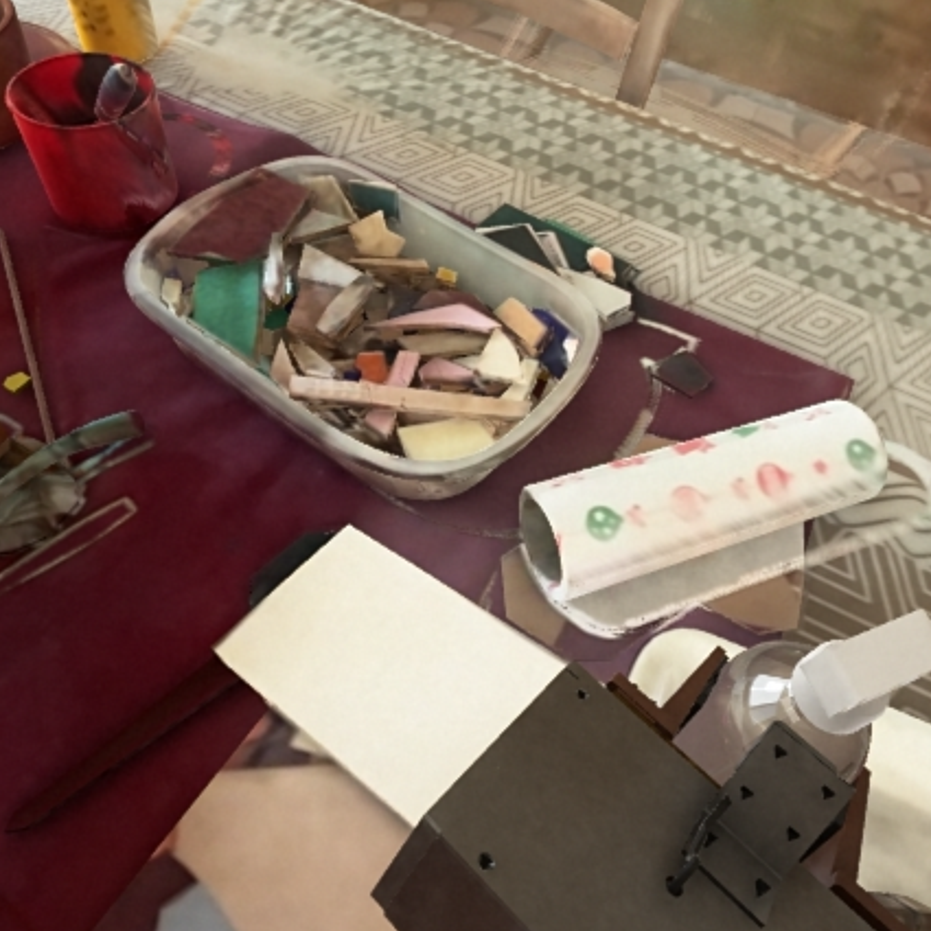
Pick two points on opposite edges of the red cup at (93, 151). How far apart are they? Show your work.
Actual size ≈ 12.9 cm
Edges: (71, 52), (111, 231)
Size in the image = √((111 - 71)² + (231 - 52)²) = 183 px
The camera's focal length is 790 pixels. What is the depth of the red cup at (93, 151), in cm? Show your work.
Depth = focal length × actual size / size in the image = 790 × 12.9 / 183 = 55.7 cm
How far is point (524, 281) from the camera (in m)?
0.543
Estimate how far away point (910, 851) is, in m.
0.397
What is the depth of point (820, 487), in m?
0.461
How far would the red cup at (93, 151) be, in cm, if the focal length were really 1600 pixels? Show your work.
Depth = focal length × actual size / size in the image = 1600 × 12.9 / 183 = 112.8 cm
